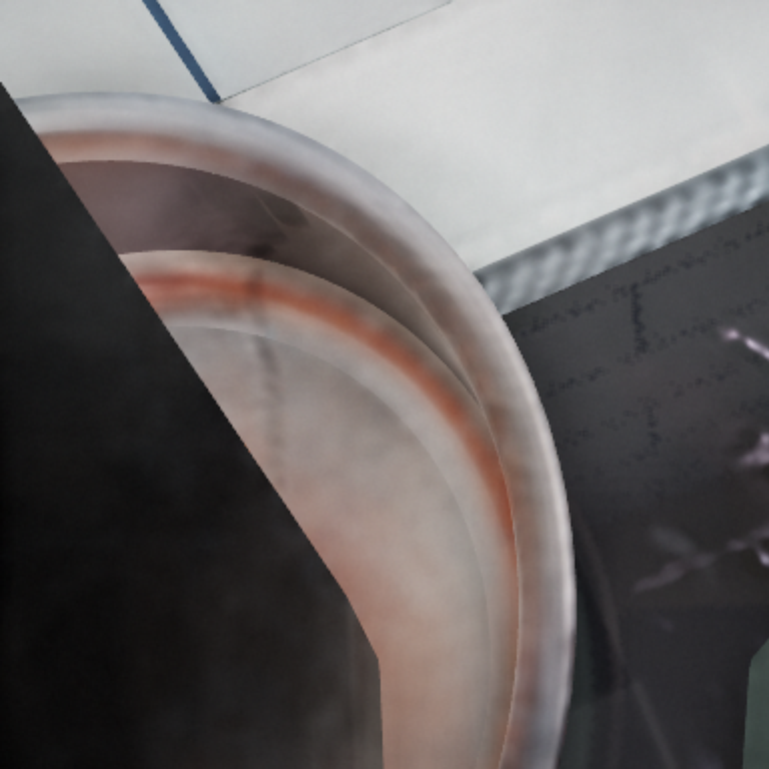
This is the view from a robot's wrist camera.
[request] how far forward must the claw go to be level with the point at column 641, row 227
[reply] 5.3 cm.
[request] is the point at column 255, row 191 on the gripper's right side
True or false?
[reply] False.
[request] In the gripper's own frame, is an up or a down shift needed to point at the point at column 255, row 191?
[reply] Up.
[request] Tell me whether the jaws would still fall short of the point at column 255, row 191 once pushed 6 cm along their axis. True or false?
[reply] False.
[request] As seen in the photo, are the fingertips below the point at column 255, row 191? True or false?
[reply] True.
